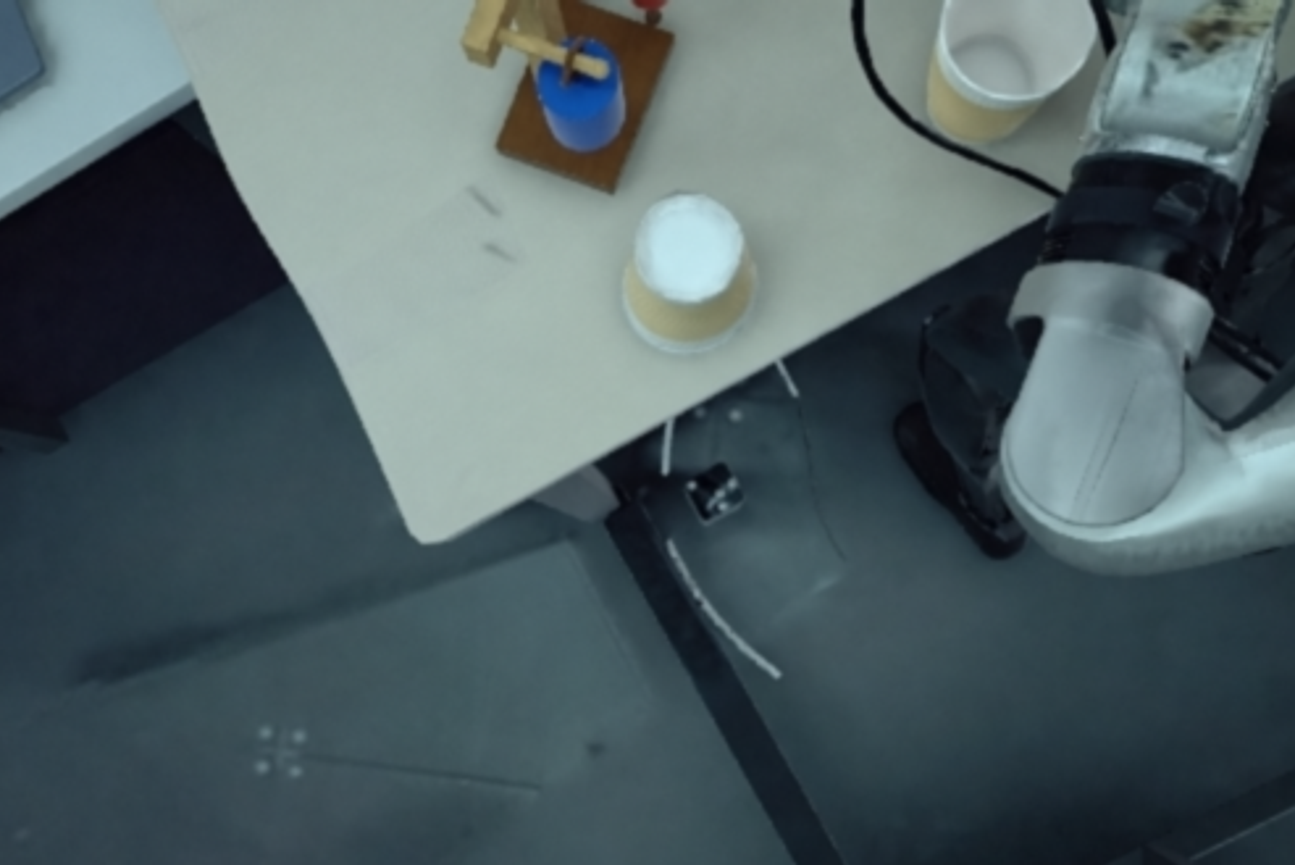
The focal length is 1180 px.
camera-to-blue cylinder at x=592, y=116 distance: 51 centimeters
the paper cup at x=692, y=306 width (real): 7 centimeters
